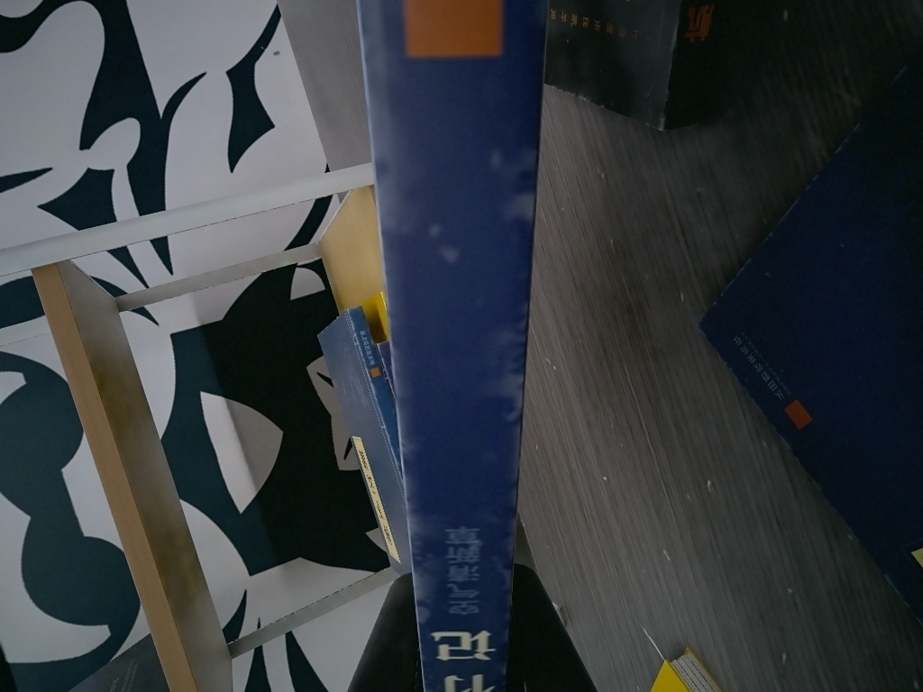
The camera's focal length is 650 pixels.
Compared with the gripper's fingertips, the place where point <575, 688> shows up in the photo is lower.
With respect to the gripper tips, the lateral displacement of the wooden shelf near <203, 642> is 15 cm to the left.
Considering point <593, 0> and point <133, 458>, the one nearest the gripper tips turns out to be point <593, 0>.
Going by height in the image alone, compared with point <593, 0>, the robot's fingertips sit lower.
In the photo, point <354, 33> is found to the left of the gripper.
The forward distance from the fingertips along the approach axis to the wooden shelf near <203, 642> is 17 cm.
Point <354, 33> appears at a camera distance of 43 cm.
